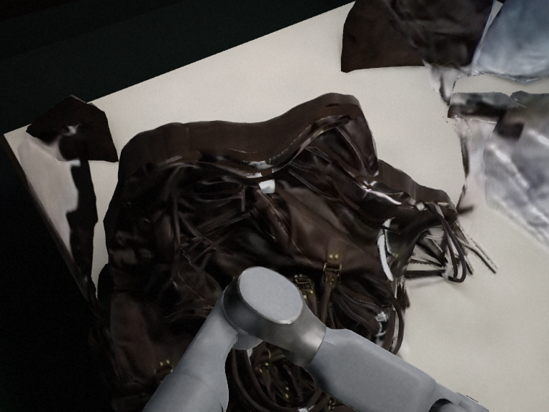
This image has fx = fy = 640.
Q1. Is the camera closer to the spot at pixel column 397, row 10 than to the dark brown handbags at column 295, row 225? Reply YES or NO.
A1. NO

Q2. Is the spot at pixel column 144, row 230 more in the foreground than the spot at pixel column 404, row 60? Reply YES or NO.
A2. YES

Q3. Camera distance of the spot at pixel column 196, row 342? A rough figure will do.
A3. Approx. 88 centimetres

Q4. Give me the range from the camera to the spot at pixel column 281, row 158. A rough figure will do.
A4. Approx. 139 centimetres

Q5. Find the distance between the dark brown handbags at column 295, row 225 and the spot at pixel column 281, row 158. A rough figure will do.
A5. Approx. 15 centimetres

Q6. what is distance of the spot at pixel column 472, row 31 to the camera
A rough figure will do.
A6. Approx. 227 centimetres

Q7. Report the depth value at the spot at pixel column 482, row 116. A rough figure will do.
A7. Approx. 207 centimetres

